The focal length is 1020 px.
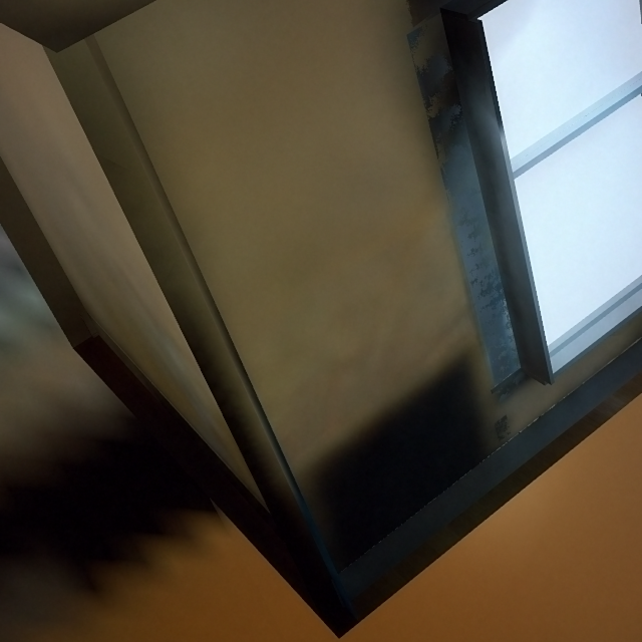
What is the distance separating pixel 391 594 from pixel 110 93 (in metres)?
2.303

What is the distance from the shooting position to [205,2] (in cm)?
270.3

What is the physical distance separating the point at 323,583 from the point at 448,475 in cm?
65.5

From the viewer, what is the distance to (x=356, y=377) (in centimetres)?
356.9

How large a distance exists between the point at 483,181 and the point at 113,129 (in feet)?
4.468

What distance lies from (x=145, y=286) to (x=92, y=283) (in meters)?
1.296

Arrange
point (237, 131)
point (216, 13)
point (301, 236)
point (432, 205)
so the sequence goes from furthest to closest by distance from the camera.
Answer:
point (432, 205) → point (301, 236) → point (237, 131) → point (216, 13)

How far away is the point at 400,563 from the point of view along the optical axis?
4110 mm

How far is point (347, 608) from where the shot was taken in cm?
400.6

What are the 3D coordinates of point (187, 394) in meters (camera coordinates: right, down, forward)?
(-0.581, 0.320, 4.429)

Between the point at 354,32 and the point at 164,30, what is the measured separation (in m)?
0.614

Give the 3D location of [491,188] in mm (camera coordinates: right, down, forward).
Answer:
(580, -453, 3481)

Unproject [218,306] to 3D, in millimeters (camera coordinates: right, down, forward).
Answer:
(-314, -44, 3117)

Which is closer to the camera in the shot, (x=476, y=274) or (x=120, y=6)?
(x=120, y=6)

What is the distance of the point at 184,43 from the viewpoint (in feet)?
8.908

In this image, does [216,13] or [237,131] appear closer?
[216,13]

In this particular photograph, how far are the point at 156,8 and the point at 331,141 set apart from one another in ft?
2.323

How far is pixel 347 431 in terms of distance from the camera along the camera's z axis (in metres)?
3.651

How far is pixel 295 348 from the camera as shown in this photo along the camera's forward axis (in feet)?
11.017

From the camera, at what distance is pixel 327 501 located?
147.10 inches

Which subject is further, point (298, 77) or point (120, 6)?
point (298, 77)

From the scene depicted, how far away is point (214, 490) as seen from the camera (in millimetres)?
4730

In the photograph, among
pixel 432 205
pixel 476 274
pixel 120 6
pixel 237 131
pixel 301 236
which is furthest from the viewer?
pixel 476 274
